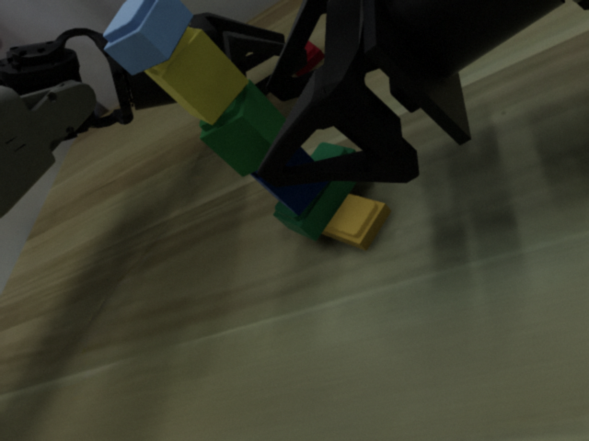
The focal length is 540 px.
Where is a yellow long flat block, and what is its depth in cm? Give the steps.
Position in the image: (363, 226)
Endpoints: (343, 242), (370, 199)
Span in the image = sqrt((370 - 343)^2 + (242 - 199)^2) = 51 px
Actual span ≈ 3.4 cm
Depth = focal length * actual span / span in the image = 540 * 3.4 / 51 = 36.0 cm
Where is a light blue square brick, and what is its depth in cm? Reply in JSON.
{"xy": [137, 42], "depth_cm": 25.4}
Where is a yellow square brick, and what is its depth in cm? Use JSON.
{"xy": [212, 75], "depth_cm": 28.0}
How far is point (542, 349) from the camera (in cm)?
24.7
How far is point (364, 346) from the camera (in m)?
0.31
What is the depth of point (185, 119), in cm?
62.6
